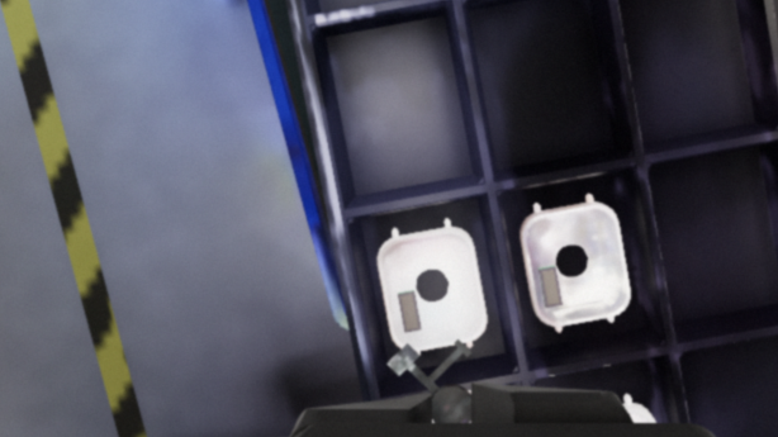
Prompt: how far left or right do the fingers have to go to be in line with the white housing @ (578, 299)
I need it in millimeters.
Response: About 53 mm to the right.

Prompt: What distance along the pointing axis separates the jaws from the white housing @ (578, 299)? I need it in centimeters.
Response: Something like 7.9 cm.

